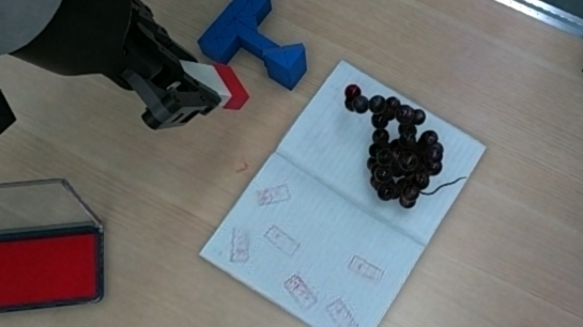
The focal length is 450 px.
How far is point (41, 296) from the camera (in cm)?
48.7
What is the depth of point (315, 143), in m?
0.539
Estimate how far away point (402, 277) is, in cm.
50.9
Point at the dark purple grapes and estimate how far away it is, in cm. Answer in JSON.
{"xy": [405, 155], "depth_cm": 47.2}
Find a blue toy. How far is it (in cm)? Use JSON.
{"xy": [249, 5], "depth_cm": 55.4}
